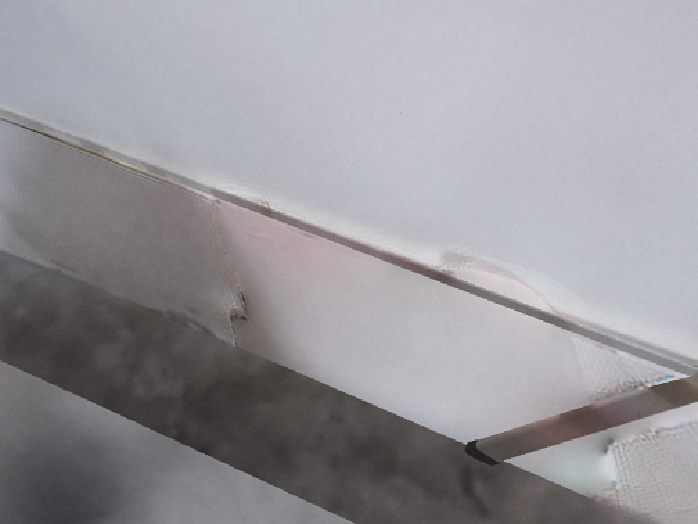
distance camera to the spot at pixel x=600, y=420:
84.5cm
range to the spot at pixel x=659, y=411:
78.2cm
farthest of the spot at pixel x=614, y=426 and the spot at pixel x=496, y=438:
the spot at pixel x=496, y=438
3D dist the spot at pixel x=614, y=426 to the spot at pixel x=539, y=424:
10.1cm
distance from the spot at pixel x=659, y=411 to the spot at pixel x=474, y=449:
32.3cm
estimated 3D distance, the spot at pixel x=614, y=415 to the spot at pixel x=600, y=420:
2.5cm
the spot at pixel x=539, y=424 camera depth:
91.7cm
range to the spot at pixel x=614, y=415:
82.4cm
